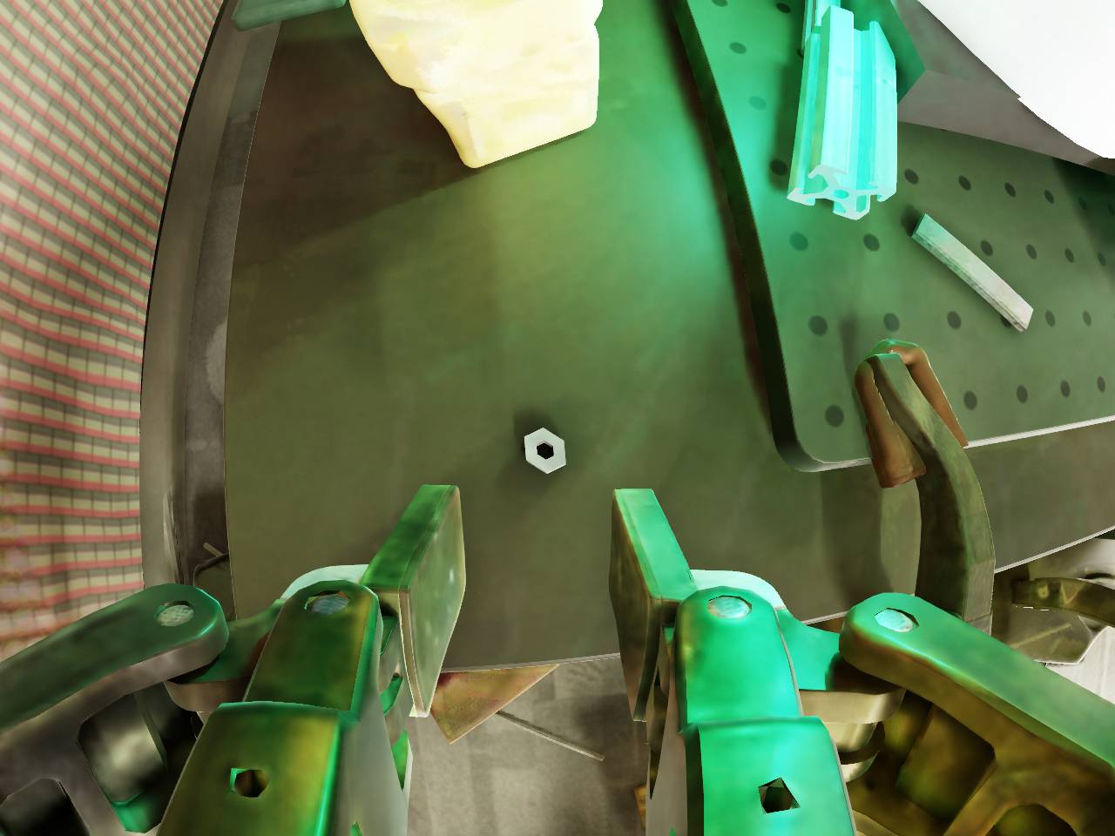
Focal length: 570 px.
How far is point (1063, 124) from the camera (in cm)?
11.6
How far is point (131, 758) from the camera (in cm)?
4.6
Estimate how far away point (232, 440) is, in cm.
15.1
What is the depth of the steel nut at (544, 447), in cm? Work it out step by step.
Physical size ≈ 1.2 cm
Endpoints: (543, 427), (547, 473)
Size in the image = √((547 − 543)² + (473 − 427)²) = 46 px
Depth = focal length × physical size ÷ size in the image = 570 × 1.2 ÷ 46 = 14.9 cm
